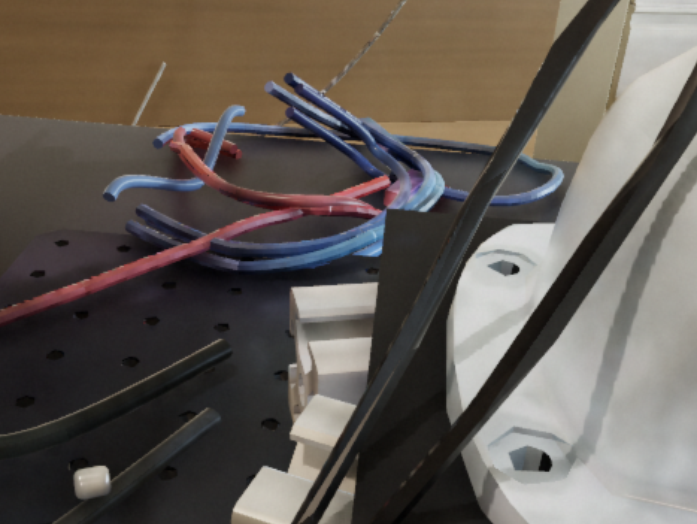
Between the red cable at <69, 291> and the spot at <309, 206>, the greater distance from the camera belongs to the spot at <309, 206>.
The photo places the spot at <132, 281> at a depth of 337 millimetres.
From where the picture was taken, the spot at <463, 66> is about 1051 millimetres away.
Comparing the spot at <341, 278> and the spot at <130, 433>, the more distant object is the spot at <341, 278>.
